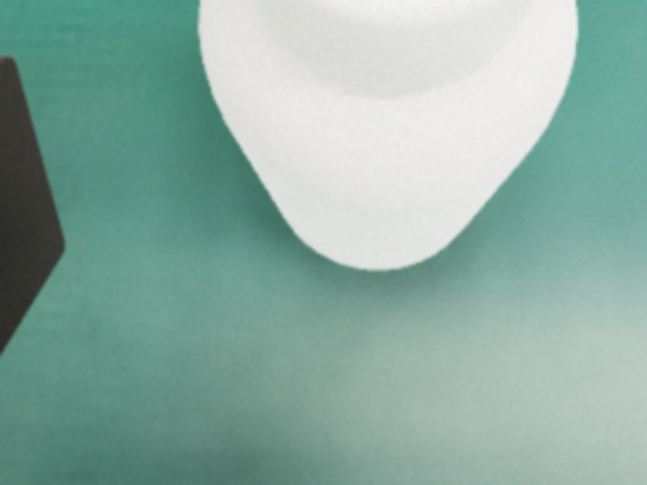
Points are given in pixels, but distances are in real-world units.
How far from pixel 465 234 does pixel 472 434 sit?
35 millimetres

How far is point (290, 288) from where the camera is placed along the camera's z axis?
12.8cm

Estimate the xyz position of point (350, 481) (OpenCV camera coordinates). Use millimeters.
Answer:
(5, 41, 123)

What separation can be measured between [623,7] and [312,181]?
0.319 ft

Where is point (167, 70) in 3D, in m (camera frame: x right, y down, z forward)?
(-0.029, -0.033, 0.135)

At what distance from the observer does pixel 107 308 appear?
0.129 m

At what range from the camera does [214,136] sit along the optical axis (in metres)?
0.133

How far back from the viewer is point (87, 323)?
0.424ft

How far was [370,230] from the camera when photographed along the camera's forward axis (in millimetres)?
81

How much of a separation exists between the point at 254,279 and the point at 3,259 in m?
0.064

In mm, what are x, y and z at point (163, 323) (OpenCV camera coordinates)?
(-28, 14, 128)

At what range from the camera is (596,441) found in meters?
0.121

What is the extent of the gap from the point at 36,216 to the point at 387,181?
0.037 m

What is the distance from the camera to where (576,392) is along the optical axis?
0.122m

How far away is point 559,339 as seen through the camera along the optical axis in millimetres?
124

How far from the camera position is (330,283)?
0.128 m
